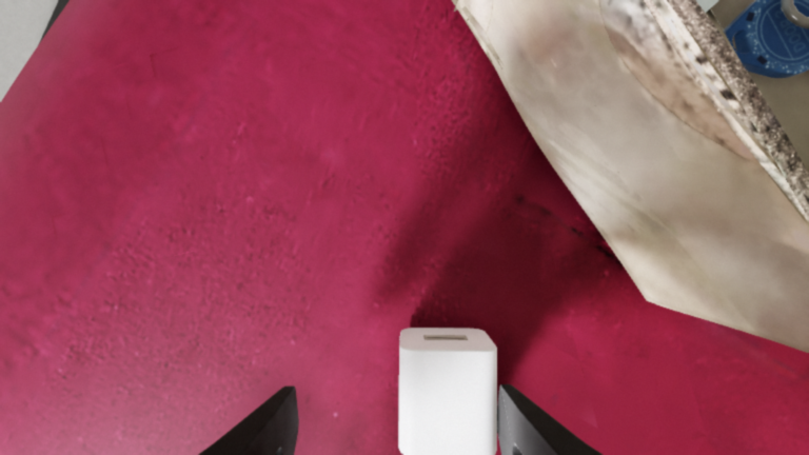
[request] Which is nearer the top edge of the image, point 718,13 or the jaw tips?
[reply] point 718,13
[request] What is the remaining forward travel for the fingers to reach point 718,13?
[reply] approx. 53 mm
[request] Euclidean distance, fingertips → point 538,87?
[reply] approx. 95 mm
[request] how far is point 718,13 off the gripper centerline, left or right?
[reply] right 103 mm
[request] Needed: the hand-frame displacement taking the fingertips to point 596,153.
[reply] right 51 mm, up 66 mm and forward 14 mm
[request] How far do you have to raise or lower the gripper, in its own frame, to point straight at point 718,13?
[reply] up 104 mm
